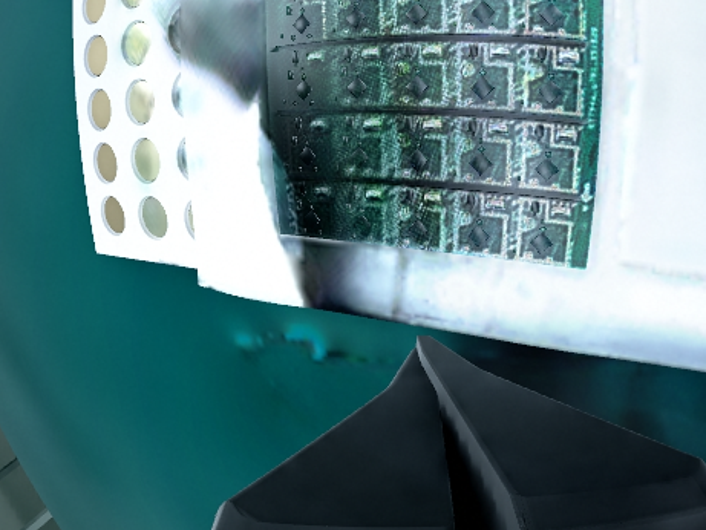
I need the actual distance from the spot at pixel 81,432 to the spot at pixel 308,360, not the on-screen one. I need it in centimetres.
~31.0cm.
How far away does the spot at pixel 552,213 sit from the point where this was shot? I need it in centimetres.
~14.2cm.
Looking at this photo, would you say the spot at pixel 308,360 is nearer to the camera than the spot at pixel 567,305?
No.
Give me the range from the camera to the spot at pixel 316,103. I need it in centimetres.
~16.3cm.
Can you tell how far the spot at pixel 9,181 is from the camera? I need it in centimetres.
~31.7cm.
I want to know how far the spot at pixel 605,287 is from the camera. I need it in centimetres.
~14.2cm.
